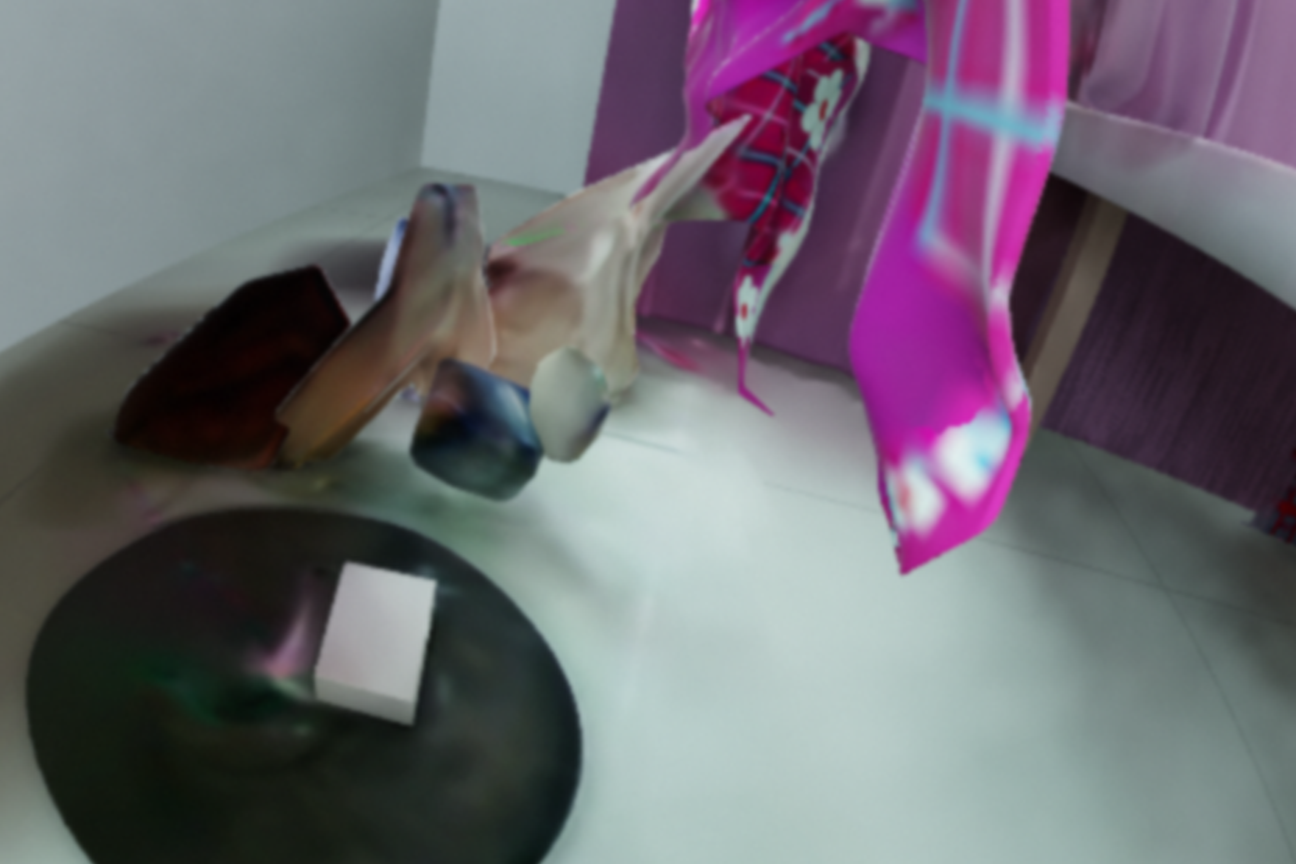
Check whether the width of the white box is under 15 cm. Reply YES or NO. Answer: YES
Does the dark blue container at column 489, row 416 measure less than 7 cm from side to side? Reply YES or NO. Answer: NO
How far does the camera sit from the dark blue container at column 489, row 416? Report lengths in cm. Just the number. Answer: 53.6
